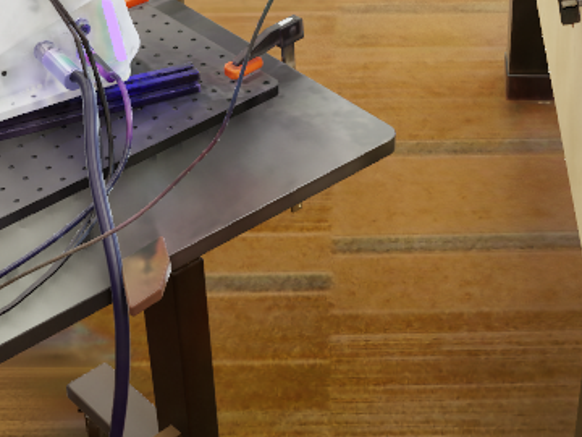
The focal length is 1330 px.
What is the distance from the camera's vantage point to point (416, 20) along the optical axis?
10.353 ft

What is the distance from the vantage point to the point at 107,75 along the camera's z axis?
130.4 centimetres

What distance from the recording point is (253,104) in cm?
140.4

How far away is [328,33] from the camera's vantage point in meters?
3.12

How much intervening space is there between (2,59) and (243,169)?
256 mm

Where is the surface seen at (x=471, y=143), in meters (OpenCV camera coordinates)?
(0.371, -0.154, 2.726)

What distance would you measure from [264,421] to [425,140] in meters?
0.85

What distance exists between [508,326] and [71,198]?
1160mm

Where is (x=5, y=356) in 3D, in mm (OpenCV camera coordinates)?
(-237, 114, 1140)

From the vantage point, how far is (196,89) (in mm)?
1407

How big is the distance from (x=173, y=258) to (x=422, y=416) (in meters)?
0.99

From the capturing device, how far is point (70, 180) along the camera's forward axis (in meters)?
1.29

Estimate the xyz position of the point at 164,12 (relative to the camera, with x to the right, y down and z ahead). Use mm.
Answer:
(-150, -244, 1579)

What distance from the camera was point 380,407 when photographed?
7.003 ft

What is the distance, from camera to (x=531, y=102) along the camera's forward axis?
2.84m

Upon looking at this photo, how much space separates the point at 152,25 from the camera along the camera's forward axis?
1.53m
